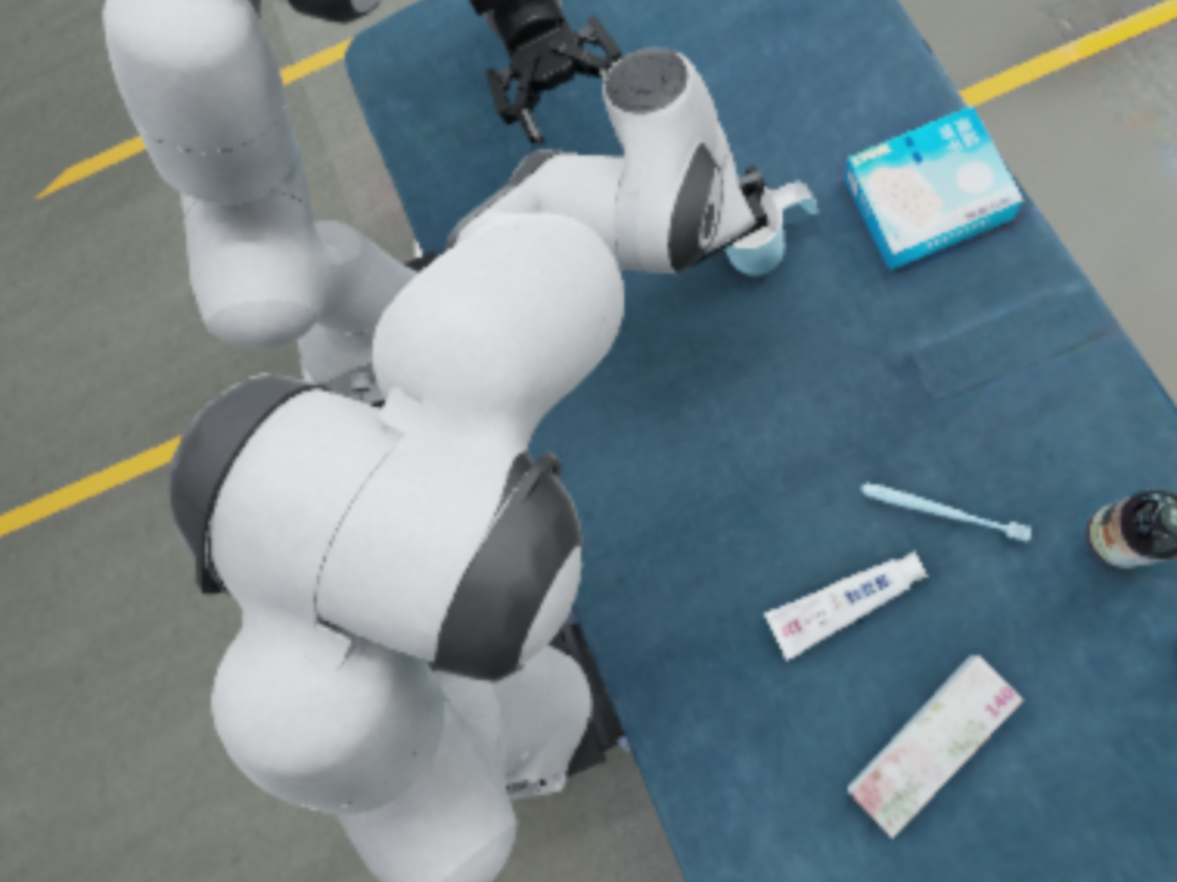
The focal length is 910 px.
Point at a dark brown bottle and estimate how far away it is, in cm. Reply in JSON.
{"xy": [1113, 541], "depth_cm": 90.0}
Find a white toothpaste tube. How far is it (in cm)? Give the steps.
Location: (833, 616)
Endpoints: (776, 636), (903, 573)
Apparent span = √((903 - 776)² + (636 - 573)²) = 142 px
Real span ≈ 15.7 cm
Distance = focal length × real span / apparent span = 910 × 15.7 / 142 = 100.6 cm
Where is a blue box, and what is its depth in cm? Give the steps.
Location: (905, 209)
Endpoints: (863, 216), (1001, 158)
Apparent span = √((1001 - 863)² + (216 - 158)²) = 150 px
Real span ≈ 17.2 cm
Distance = focal length × real span / apparent span = 910 × 17.2 / 150 = 104.3 cm
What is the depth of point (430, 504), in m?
0.442
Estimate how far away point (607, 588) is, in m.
1.065
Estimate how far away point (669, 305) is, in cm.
114.4
